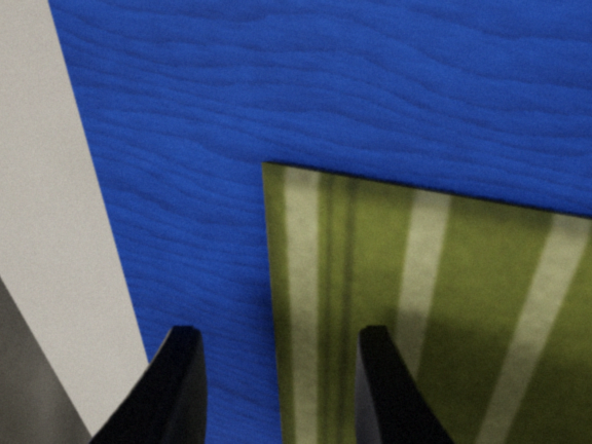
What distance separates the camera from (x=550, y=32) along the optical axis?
0.106 m

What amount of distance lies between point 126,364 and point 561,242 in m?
0.313

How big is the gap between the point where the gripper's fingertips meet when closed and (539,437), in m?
0.075

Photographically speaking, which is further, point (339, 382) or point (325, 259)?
point (339, 382)

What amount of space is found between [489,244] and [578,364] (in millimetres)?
42

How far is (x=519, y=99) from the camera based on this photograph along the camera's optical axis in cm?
11.6

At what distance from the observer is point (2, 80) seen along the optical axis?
0.861 ft

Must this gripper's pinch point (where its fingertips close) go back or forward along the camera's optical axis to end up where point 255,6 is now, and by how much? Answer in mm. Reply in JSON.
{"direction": "back", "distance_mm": 34}

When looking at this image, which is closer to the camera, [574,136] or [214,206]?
[574,136]

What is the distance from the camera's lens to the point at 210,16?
122mm

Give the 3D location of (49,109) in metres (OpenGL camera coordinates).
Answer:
(-0.093, 0.043, -0.266)

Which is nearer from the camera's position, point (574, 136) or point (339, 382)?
point (574, 136)

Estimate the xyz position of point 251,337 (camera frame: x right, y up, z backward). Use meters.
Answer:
(-0.012, -0.032, -0.192)

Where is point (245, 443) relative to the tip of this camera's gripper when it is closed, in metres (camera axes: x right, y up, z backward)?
(-0.014, -0.044, -0.088)

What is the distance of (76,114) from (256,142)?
0.482ft

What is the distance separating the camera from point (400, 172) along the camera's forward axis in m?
0.135

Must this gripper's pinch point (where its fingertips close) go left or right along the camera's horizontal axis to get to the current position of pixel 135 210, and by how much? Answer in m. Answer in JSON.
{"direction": "left", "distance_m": 0.035}

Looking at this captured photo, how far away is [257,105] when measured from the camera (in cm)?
13.3

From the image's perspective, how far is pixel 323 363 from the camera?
0.182 m

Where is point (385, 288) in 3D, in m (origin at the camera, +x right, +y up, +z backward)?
(0.020, -0.015, -0.153)

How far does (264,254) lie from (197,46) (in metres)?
0.055

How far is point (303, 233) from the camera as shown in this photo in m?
0.148

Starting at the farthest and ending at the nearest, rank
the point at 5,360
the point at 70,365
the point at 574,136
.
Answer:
the point at 5,360, the point at 70,365, the point at 574,136

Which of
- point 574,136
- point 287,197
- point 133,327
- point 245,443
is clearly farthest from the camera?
point 133,327

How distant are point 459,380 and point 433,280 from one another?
3.7 cm

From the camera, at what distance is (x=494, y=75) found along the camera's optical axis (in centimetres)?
11.4

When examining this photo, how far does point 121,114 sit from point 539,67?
3.25 inches
